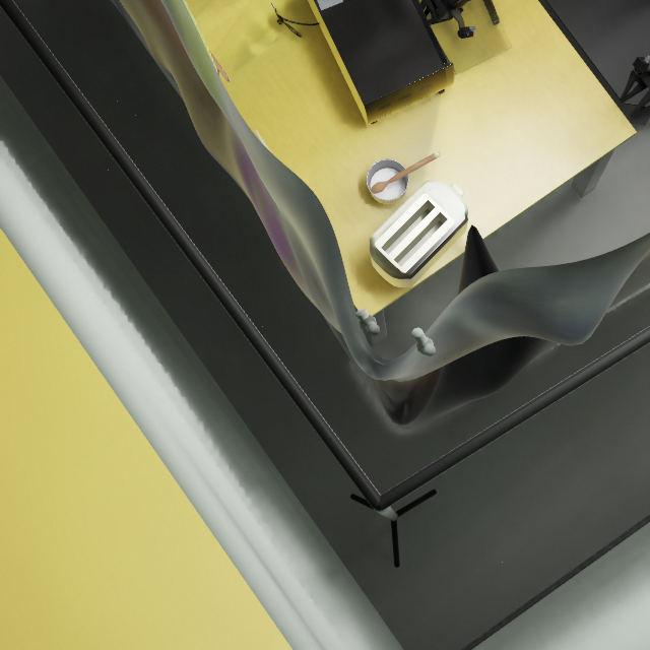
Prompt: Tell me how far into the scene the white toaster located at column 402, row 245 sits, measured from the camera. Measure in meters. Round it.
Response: 4.2 m.

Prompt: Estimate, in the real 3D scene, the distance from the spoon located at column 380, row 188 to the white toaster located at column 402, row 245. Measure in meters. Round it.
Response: 0.2 m.

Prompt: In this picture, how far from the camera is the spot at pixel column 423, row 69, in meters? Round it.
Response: 4.2 m.

